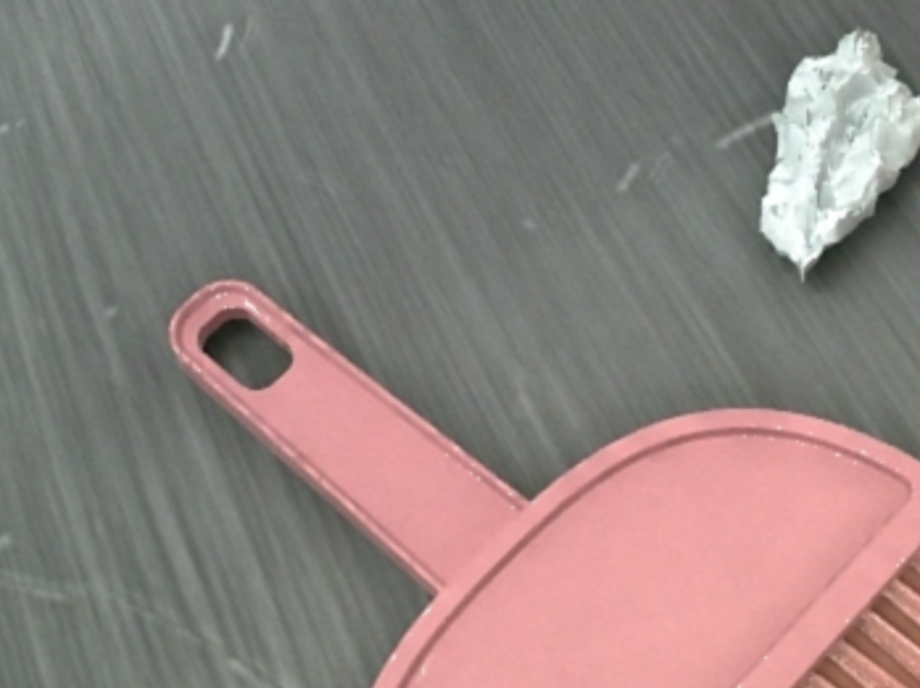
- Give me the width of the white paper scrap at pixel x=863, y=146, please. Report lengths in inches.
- 1.4 inches
